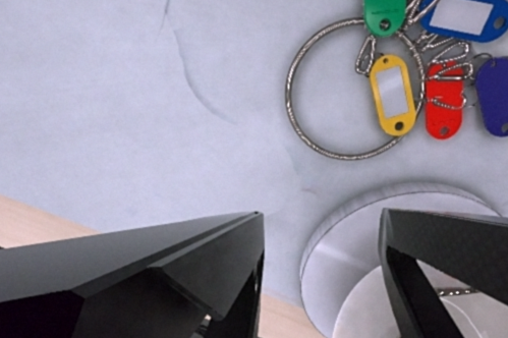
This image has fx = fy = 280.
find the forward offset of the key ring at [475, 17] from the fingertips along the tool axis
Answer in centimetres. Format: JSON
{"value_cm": 9.5}
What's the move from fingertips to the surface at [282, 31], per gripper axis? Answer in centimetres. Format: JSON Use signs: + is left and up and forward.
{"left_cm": 1.3, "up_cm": 7.4, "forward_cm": 10.4}
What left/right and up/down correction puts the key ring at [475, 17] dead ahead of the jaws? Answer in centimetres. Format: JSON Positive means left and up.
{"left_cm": -9.2, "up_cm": 7.8}
